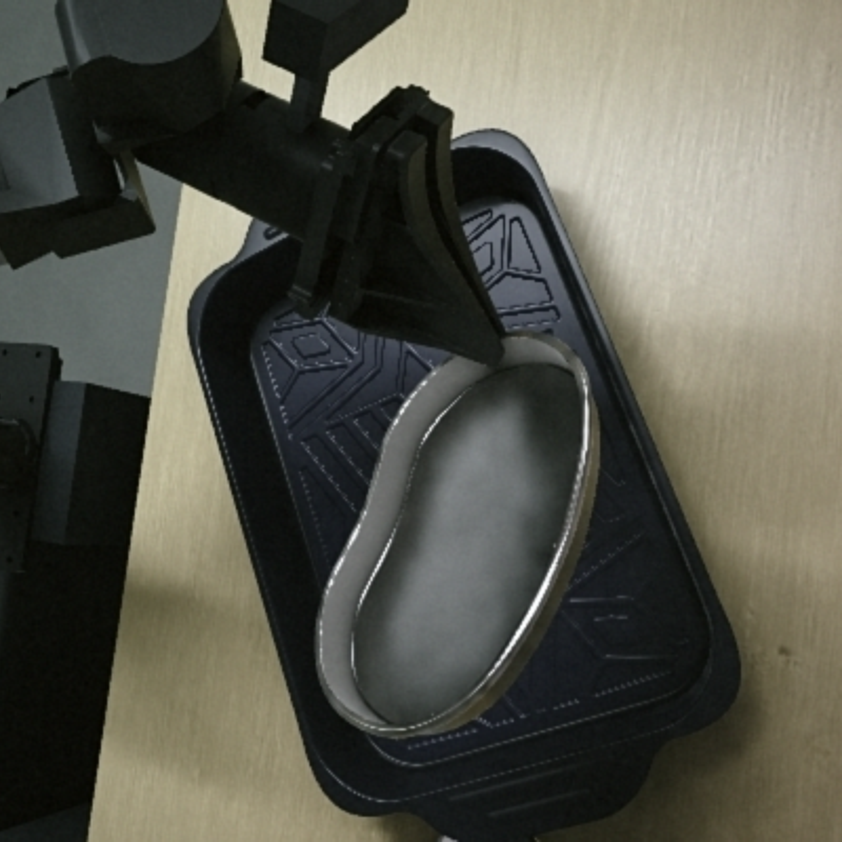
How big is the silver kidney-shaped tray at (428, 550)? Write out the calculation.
Real size ≈ 19.5 cm
Edge pixels: (386, 736), (546, 334)
Apparent size = √((546 - 386)² + (736 - 334)²) = 433 px
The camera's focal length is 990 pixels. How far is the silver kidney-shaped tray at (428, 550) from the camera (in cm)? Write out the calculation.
Distance = focal length · real size / apparent size = 990 · 19.5 / 433 = 44.6 cm
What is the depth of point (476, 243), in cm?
70.1
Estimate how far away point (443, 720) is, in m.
0.39
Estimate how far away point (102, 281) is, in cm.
181.7
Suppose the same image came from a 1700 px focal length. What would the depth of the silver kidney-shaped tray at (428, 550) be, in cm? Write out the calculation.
Distance = focal length · real size / apparent size = 1700 · 19.5 / 433 = 76.6 cm
